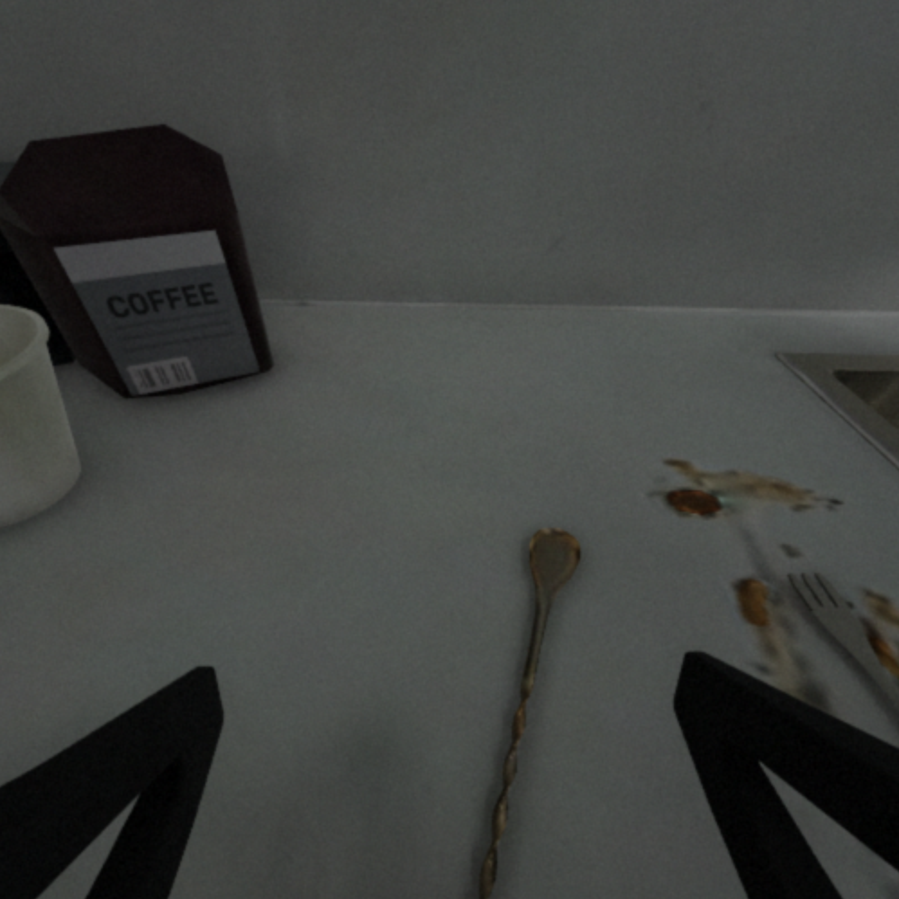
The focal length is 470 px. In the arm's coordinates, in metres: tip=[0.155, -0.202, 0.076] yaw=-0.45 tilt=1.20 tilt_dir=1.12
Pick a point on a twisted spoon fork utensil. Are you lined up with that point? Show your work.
Twisted spoon fork utensil: at (563, 561)
Going straight down, the gripper lands at: (436, 792)
Gap right in the image ≈ 0.055 m
Gap up in the image ≈ 0.084 m
Image right, in the arm's axes = (cos(yaw), sin(yaw)) = (cos(-0.45), sin(-0.45)) = (0.900, -0.435)
Image up, in the arm's axes = (-sin(yaw), cos(yaw)) = (0.435, 0.900)
Move = gap right × image right + gap up × image up = 0.055 × (0.900, -0.435) + 0.084 × (0.435, 0.900) = (0.086, 0.052) m
Target = tip + move = (0.155, -0.202) + (0.086, 0.052) = (0.241, -0.150) m
Length of the move = √(0.086² + 0.052²) = 0.100 m
Lined up (within 0.02 m)? 0.100 ≥ 0.02, so no
